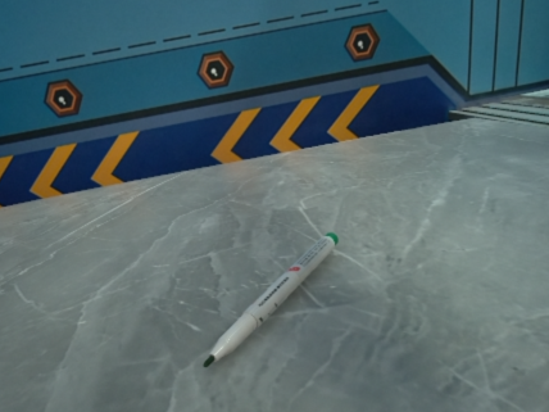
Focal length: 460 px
Depth comparison of the surface at (152, 295) and the surface at (237, 73): the farther is the surface at (237, 73).
In the real scene, the white pen at (268, 295) and the surface at (123, 403) are separated by 3.3 inches, point to point.
A string stretched from the surface at (84, 249) to the surface at (436, 181) would measure 11.4 inches.
The surface at (228, 227) appears at a camera distance of 13.9 inches.
From the surface at (152, 295) to the surface at (421, 16) it is 21.9 inches.
The distance between the lens and the white pen at (268, 295) is 8.9 inches.
Judging by eye, the surface at (436, 181) is 15.5 inches from the camera.
